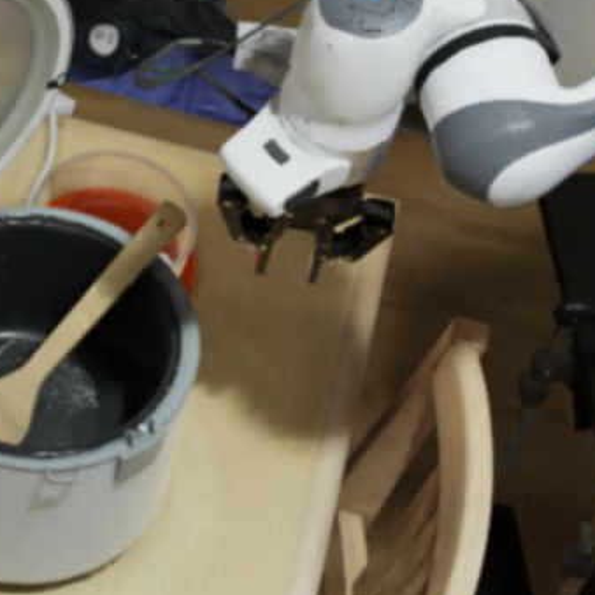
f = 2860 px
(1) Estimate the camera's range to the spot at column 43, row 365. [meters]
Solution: 2.35
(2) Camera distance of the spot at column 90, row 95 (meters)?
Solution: 2.82
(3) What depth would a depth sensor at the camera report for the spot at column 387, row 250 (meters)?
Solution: 2.69
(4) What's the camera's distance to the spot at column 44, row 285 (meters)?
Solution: 2.42
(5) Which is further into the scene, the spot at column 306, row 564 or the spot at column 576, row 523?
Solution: spot at column 576, row 523
